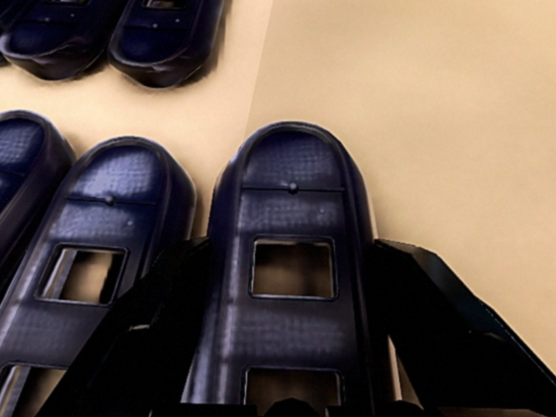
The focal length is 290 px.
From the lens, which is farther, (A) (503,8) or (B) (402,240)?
(A) (503,8)

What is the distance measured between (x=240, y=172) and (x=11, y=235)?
90mm

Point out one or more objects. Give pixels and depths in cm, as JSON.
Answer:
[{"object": "navy plastic housing", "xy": [147, 44], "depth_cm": 15.1}]

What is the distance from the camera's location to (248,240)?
0.10 meters

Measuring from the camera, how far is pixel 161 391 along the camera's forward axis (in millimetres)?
60

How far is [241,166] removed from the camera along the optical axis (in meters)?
0.11

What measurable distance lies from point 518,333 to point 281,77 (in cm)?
15.8

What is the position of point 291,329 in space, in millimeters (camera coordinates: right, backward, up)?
(4, -83, -34)

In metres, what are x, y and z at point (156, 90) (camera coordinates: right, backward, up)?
(-0.069, -0.160, 0.067)

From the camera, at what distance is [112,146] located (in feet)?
0.40

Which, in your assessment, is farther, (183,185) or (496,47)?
(496,47)

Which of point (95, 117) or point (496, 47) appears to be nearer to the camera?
point (95, 117)

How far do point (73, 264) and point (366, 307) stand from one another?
114 mm

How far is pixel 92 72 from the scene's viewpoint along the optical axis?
166mm

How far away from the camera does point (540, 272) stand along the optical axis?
0.12m

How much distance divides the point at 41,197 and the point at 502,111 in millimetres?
224

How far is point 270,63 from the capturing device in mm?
172

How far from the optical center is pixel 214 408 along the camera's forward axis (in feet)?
0.09
